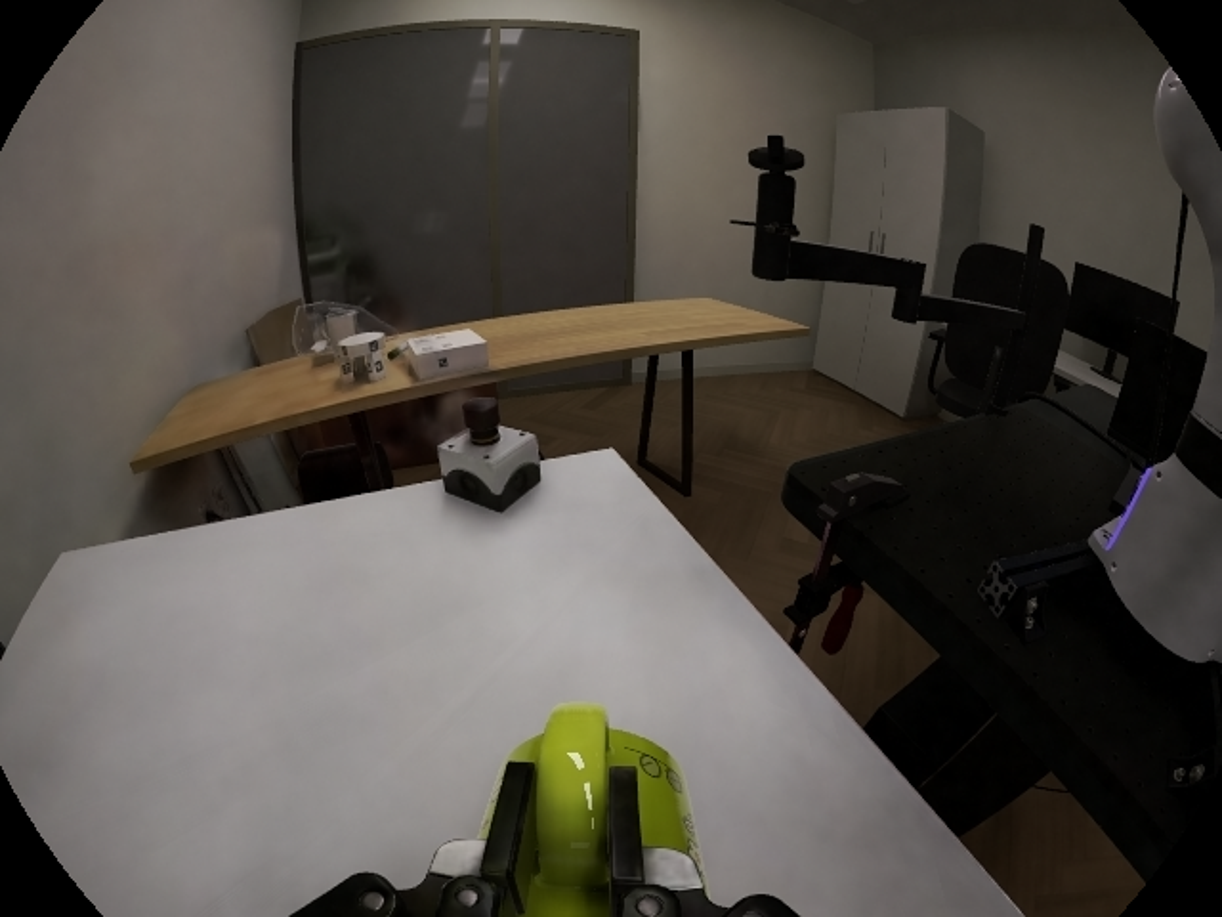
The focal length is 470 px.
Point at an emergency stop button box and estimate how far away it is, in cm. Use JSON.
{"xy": [466, 459], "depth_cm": 44.4}
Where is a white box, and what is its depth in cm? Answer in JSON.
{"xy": [442, 356], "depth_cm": 94.6}
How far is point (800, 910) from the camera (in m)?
0.148
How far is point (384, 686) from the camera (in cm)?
27.2
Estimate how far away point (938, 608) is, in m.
0.264
